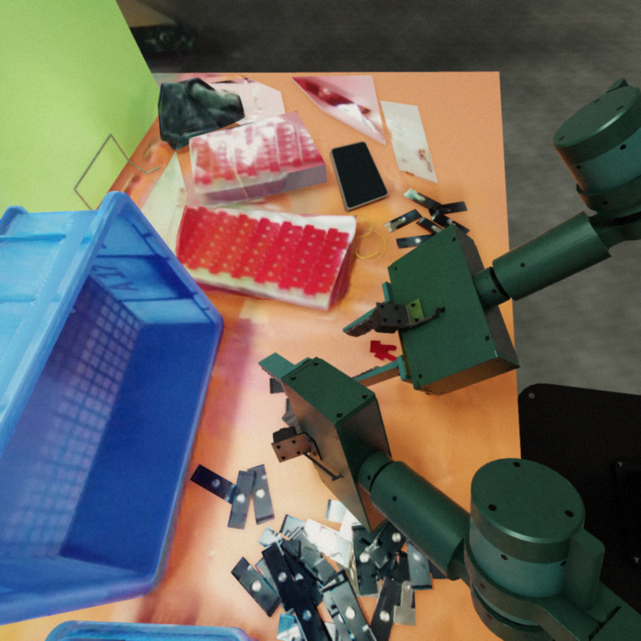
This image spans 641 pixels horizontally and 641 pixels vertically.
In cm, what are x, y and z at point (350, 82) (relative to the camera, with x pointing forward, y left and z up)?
(84.1, -6.5, 50.7)

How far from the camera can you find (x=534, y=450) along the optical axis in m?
0.795

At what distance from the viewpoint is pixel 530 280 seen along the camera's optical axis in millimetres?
337

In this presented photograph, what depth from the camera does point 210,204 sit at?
2.296 feet

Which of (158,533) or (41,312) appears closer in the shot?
(41,312)

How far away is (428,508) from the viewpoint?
0.283 metres

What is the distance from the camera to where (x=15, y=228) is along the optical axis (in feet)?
1.268

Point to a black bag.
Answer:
(199, 102)

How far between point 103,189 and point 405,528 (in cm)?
77.7

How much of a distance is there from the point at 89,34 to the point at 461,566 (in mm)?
913

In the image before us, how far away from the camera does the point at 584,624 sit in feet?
0.624

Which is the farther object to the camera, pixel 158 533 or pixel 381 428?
pixel 158 533

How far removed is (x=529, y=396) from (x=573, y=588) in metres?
0.732

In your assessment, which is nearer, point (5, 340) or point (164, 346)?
point (5, 340)

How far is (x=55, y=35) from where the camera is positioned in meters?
0.616

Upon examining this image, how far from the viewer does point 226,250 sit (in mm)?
618

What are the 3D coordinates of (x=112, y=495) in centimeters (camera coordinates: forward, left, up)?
(47.6, 25.0, -21.1)
